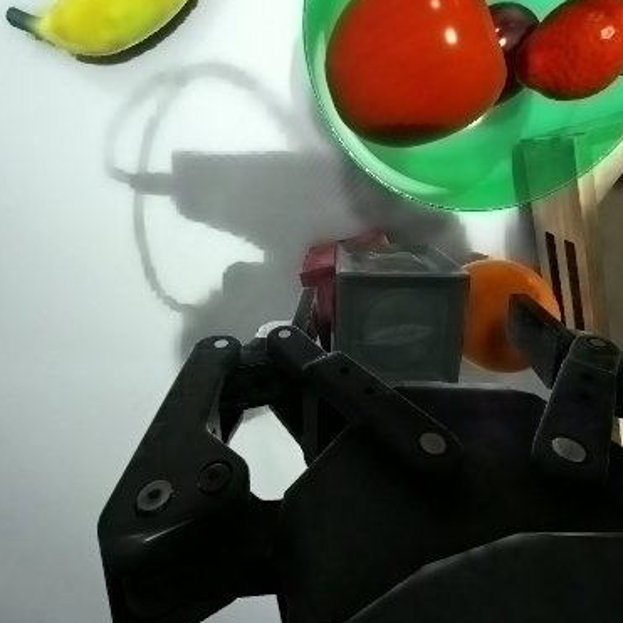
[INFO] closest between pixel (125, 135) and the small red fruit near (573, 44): The small red fruit near (573, 44)
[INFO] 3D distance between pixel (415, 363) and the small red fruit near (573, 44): 15cm
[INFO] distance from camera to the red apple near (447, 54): 10cm
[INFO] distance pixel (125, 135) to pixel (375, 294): 20cm
